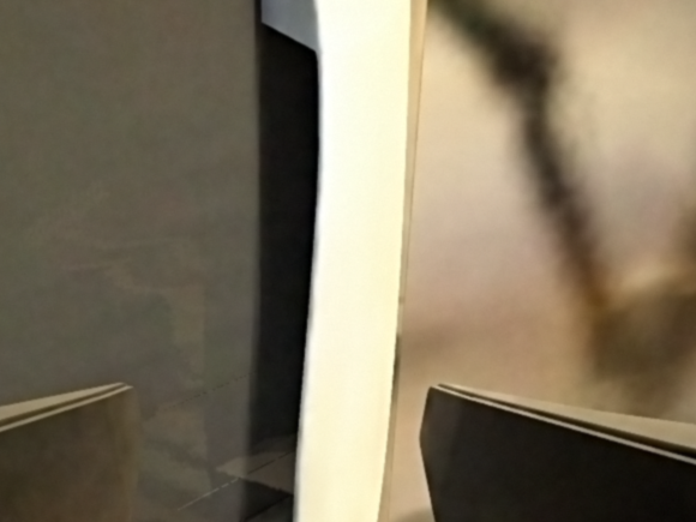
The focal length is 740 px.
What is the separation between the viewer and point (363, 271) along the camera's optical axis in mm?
139

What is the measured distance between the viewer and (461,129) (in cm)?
79.5

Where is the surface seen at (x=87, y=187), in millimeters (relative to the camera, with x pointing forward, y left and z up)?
(116, 42, 12)

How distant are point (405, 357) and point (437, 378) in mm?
77

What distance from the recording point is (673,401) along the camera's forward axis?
1252 millimetres

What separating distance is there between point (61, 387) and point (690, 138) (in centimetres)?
90.4

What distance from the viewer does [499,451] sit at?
7.4 cm

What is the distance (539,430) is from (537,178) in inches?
32.81

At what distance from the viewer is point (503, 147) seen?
2.711 feet

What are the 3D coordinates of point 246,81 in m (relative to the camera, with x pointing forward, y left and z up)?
(0.127, 0.017, 0.030)

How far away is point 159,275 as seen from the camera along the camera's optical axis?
0.439 feet

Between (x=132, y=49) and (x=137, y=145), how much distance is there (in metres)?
0.015

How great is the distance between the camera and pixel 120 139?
0.117m

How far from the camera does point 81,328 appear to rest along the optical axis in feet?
0.420

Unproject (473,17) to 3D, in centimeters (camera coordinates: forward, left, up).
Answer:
(72.2, -11.4, 22.6)

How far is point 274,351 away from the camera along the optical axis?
164 mm

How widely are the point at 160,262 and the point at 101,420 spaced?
0.056 meters

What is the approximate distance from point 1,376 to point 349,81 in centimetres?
7.7
